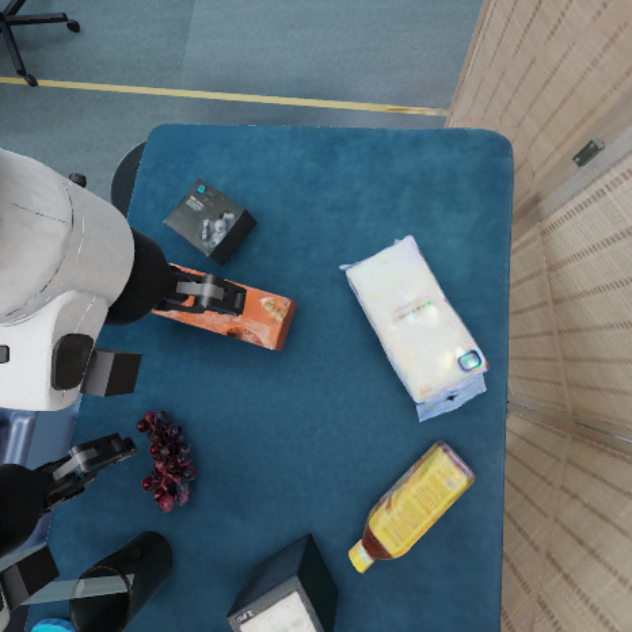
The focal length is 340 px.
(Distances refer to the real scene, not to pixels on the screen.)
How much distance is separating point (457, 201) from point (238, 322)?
0.420 meters

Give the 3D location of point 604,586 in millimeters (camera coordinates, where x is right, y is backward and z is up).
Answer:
(416, -510, -385)

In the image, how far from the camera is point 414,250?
472 millimetres

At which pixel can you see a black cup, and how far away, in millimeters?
[155, 567], 528 millimeters

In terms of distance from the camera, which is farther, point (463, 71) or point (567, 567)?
point (463, 71)

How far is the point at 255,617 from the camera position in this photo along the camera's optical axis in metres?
0.447

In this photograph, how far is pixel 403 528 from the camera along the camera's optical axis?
46.6cm

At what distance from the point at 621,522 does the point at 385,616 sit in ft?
1.301

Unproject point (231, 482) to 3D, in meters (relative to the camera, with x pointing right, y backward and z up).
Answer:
(-0.132, -0.568, -0.258)

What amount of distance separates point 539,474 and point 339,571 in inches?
21.84

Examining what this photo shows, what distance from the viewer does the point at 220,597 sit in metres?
0.551

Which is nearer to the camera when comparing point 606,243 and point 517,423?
point 606,243

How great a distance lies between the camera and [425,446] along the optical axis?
1.724ft

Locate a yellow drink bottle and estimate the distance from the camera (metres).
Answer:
[426, 490], 0.466 metres

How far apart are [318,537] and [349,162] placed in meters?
0.616

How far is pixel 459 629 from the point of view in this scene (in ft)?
1.621

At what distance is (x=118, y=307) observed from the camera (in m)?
0.229

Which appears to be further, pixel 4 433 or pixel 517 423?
pixel 517 423

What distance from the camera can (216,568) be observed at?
0.557m
